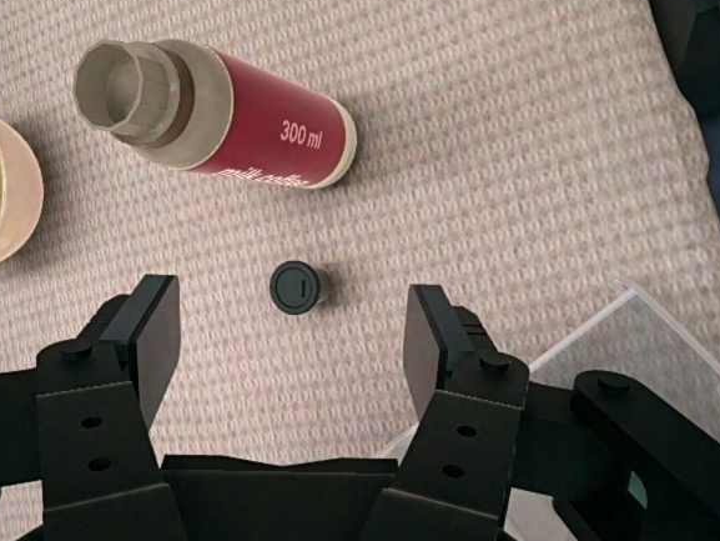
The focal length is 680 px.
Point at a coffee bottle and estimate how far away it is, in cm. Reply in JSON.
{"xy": [141, 98], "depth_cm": 23.7}
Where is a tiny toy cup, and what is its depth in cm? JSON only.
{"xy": [293, 280], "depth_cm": 37.4}
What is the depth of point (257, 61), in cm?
41.5
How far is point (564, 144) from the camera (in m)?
0.35
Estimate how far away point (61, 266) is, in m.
0.48
